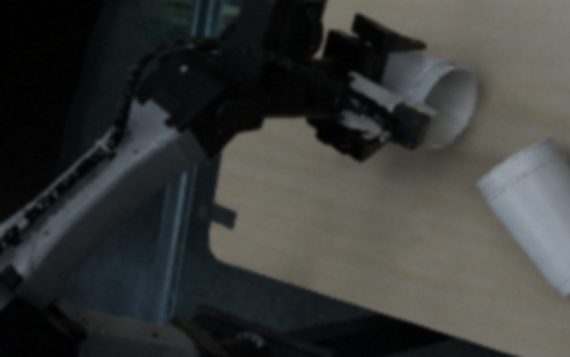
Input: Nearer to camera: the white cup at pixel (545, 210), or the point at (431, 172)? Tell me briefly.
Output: It's the white cup at pixel (545, 210).
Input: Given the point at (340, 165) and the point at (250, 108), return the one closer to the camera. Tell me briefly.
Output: That's the point at (250, 108).
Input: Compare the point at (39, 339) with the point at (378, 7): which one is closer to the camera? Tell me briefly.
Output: The point at (39, 339) is closest.
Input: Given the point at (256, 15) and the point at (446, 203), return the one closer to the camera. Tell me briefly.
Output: the point at (256, 15)
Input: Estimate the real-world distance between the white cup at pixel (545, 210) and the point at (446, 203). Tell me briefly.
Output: Around 0.160 m.
